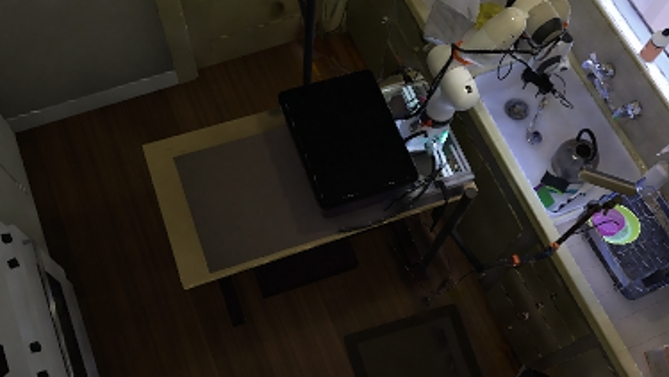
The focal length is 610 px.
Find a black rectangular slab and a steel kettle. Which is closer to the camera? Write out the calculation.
Black rectangular slab: at (323, 115), depth: about 228.3 cm
Steel kettle: at (582, 150), depth: about 272.5 cm
Compare the depths: 228.3 < 272.5
Closer: black rectangular slab
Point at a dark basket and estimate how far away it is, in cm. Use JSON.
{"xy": [660, 277], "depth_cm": 221.8}
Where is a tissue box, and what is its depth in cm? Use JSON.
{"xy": [660, 368], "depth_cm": 215.8}
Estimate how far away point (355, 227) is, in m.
2.306
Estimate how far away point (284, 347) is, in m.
3.083
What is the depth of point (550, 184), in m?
2.634
